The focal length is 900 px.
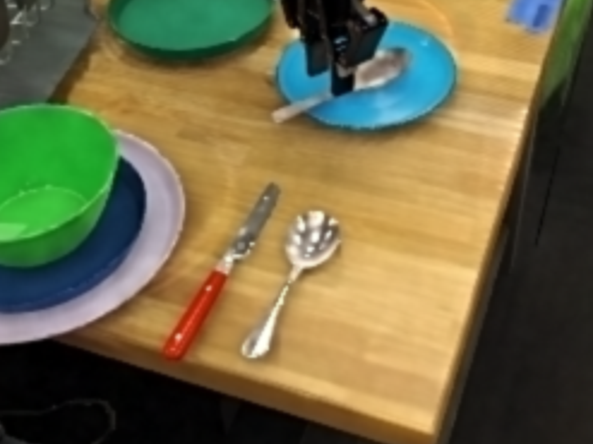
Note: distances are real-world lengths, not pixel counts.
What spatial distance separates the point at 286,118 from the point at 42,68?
0.862 feet

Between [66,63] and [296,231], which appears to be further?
[66,63]

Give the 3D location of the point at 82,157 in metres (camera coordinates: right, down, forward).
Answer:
(-0.183, -0.056, 0.768)

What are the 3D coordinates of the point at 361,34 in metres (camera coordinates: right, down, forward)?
(0.053, -0.152, 0.721)

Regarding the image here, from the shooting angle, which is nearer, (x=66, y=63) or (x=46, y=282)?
(x=46, y=282)

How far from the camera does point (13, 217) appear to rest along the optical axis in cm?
76.3

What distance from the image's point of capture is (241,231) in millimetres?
749

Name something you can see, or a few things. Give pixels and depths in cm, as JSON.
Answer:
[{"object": "green bowl", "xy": [25, 202], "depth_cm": 77.4}, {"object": "bright blue plate", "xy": [418, 87], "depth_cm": 86.2}, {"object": "dark green plate", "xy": [190, 18], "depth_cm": 97.4}, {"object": "silver spoon", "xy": [308, 248], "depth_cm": 73.5}, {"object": "butter knife", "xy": [176, 342], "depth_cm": 66.5}]

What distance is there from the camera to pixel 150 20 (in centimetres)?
97.5

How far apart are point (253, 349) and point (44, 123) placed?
278mm

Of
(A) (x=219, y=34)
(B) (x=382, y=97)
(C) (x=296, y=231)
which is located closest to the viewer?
(C) (x=296, y=231)

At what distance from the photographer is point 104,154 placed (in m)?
0.744

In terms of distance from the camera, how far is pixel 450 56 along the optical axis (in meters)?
0.882

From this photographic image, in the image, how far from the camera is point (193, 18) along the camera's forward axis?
3.195 feet

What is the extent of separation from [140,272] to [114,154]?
0.316 feet

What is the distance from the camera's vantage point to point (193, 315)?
0.682 metres

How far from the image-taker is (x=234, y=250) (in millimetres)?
734

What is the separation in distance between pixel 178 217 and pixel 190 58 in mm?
235
